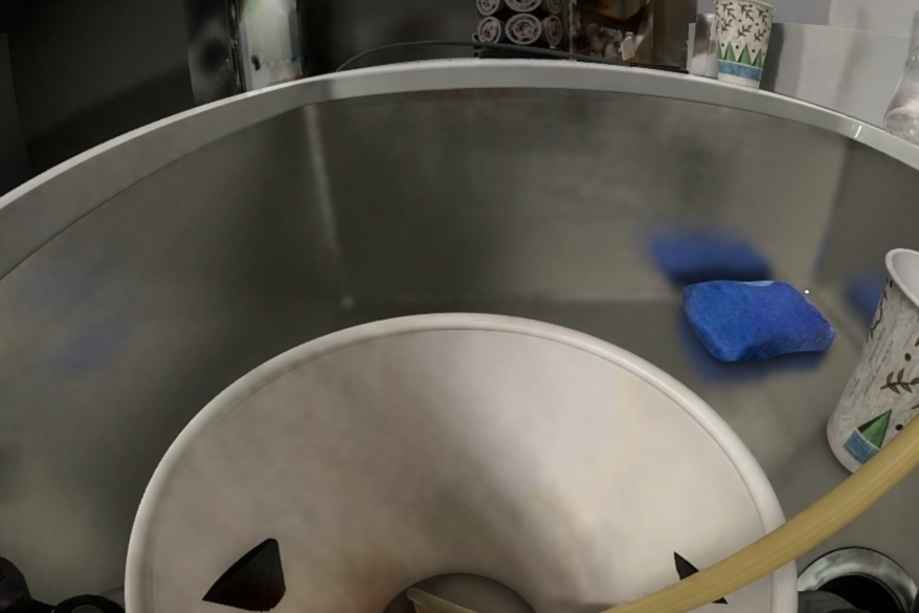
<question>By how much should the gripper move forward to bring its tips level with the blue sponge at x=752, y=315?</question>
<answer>The axial distance from the jaws to the blue sponge at x=752, y=315 is 0.162 meters.</answer>
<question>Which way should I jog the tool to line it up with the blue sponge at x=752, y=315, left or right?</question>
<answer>Relative to the end effector, the blue sponge at x=752, y=315 falls on the right.</answer>
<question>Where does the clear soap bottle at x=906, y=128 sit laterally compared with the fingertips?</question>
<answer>The side-to-side move that centers the gripper on the clear soap bottle at x=906, y=128 is 0.327 meters to the right.</answer>
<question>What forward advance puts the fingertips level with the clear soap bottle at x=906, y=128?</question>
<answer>Measured along the approach axis, the fingertips are short of the clear soap bottle at x=906, y=128 by 0.065 meters.</answer>
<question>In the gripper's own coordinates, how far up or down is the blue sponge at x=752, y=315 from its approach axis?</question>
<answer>For the arm to point straight at the blue sponge at x=752, y=315, its up/down shift in the gripper's own frame is 0.065 meters up.</answer>
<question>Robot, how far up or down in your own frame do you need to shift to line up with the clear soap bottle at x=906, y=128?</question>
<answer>The end-effector-frame vertical offset from the gripper line to the clear soap bottle at x=906, y=128 comes out to 0.194 meters up.</answer>
